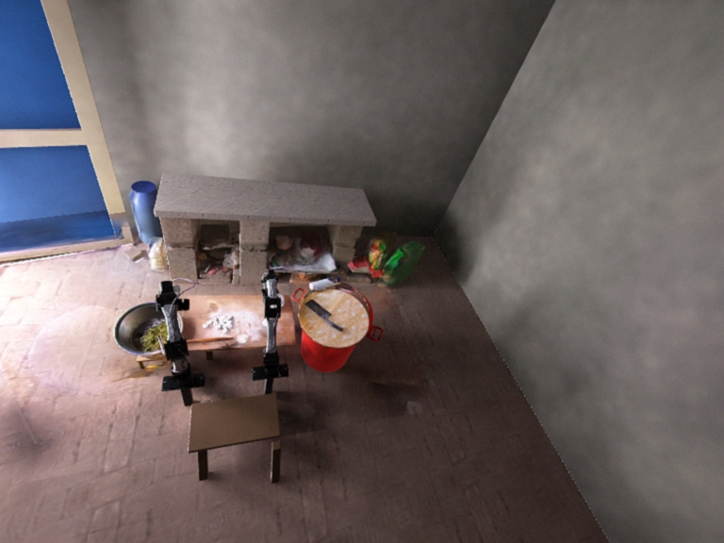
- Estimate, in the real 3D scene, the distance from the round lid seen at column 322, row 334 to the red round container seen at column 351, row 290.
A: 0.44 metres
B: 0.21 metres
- A
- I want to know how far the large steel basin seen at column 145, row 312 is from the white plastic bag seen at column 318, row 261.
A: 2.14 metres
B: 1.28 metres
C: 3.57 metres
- B
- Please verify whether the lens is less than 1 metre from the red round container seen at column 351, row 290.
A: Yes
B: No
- B
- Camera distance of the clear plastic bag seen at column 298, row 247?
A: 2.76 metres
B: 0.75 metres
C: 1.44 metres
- A
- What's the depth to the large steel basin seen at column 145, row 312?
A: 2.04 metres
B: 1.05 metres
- A
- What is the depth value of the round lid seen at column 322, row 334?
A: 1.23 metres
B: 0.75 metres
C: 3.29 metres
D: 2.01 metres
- D
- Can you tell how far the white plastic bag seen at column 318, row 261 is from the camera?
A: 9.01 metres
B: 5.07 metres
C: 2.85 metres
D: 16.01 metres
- C
